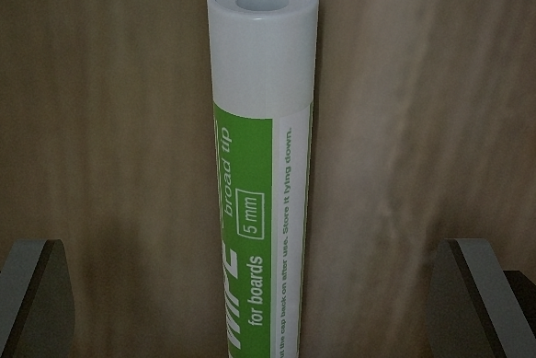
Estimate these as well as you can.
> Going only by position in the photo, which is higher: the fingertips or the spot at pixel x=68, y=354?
the fingertips
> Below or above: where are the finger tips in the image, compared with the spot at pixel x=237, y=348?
above
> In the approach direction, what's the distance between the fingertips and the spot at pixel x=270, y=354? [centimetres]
1.2cm
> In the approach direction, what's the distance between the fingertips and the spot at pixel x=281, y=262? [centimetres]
1.3cm
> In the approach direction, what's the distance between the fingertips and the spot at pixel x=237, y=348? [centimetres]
1.5cm
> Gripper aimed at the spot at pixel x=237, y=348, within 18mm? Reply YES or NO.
NO
